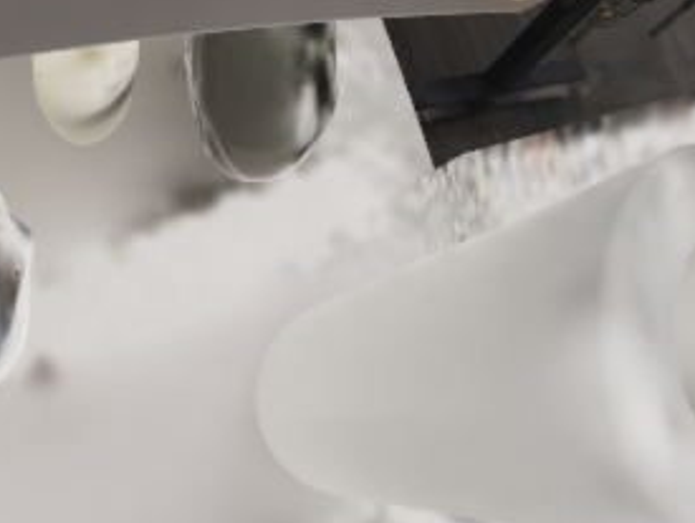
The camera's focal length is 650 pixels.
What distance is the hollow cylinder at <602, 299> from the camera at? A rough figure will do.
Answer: The z-distance from the camera to the hollow cylinder at <602, 299> is 8 centimeters.
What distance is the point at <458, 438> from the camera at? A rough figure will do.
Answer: The z-distance from the camera to the point at <458, 438> is 11 centimeters.
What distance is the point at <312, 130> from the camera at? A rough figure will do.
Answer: The z-distance from the camera to the point at <312, 130> is 24 centimeters.
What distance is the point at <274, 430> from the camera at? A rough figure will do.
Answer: The z-distance from the camera to the point at <274, 430> is 24 centimeters.
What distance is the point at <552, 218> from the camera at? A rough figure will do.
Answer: The z-distance from the camera to the point at <552, 218> is 11 centimeters.
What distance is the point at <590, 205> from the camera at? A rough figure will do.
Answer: The z-distance from the camera to the point at <590, 205> is 10 centimeters.
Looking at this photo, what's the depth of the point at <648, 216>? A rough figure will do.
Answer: Seen from the camera, the point at <648, 216> lies at a depth of 9 centimeters.
